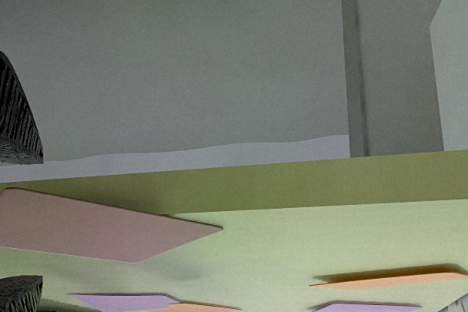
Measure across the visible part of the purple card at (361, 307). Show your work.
True size ≈ 10.3 cm
Opposite edges: (319, 308), (422, 307)
Size in the image = √((422 - 319)² + (308 - 307)²) = 103 px
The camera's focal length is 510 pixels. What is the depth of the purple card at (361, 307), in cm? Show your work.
Depth = focal length × true size / size in the image = 510 × 10.3 / 103 = 51.0 cm
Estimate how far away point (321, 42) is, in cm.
133.6
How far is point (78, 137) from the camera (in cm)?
193.9
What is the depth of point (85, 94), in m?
1.62
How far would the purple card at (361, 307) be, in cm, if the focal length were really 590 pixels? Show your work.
Depth = focal length × true size / size in the image = 590 × 10.3 / 103 = 59.0 cm
